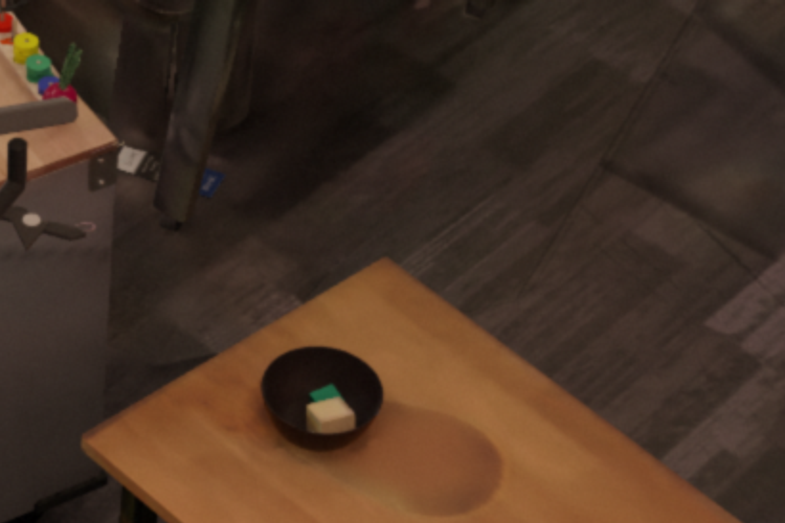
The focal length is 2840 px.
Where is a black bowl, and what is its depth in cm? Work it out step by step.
Position in the image: (334, 366)
Edge pixels: (262, 399), (382, 399)
Size in the image = 382 − 262 = 120 px
Real size ≈ 16.8 cm
Distance = focal length × real size / size in the image = 2840 × 16.8 / 120 = 397.6 cm
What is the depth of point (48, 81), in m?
4.174
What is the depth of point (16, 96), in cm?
417.8
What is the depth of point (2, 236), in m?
4.128
